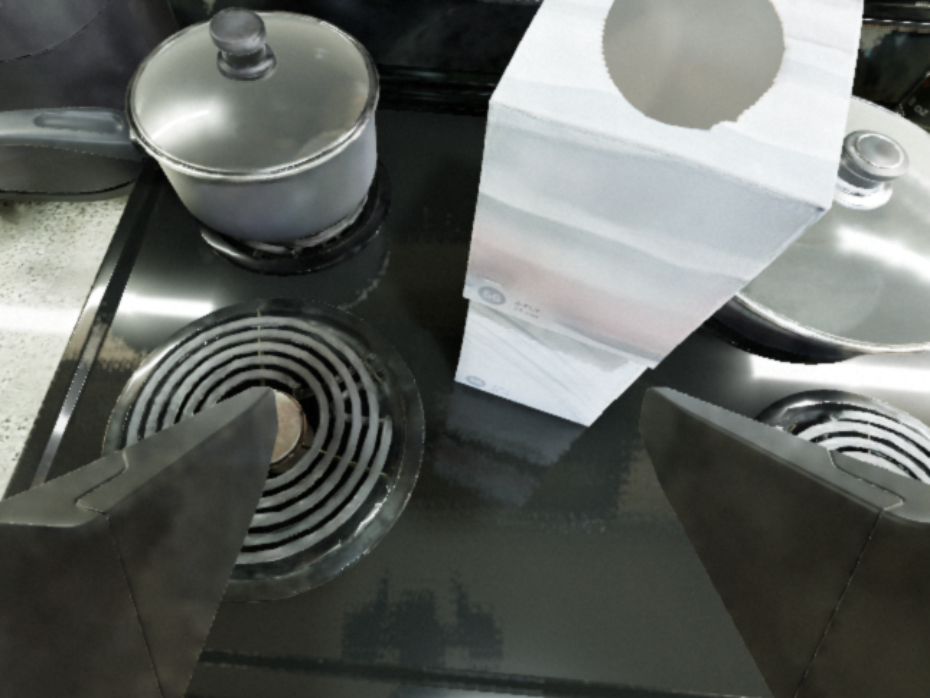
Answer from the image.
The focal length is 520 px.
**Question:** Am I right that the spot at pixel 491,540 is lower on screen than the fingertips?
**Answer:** Yes

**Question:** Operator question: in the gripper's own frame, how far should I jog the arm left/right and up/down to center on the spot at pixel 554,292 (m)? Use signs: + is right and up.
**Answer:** 0.057, -0.017

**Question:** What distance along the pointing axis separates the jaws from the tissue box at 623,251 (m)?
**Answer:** 0.108

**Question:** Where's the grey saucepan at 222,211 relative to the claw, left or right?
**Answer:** left

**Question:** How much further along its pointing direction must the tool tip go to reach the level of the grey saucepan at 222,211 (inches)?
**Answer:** 12.8

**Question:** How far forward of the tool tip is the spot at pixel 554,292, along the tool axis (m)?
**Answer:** 0.144

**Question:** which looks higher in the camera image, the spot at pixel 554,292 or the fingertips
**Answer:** The spot at pixel 554,292

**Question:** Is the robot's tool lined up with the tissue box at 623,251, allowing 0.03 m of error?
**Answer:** No

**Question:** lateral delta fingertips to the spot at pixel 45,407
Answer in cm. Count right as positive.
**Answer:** -28.6

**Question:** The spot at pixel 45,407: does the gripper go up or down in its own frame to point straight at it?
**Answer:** down

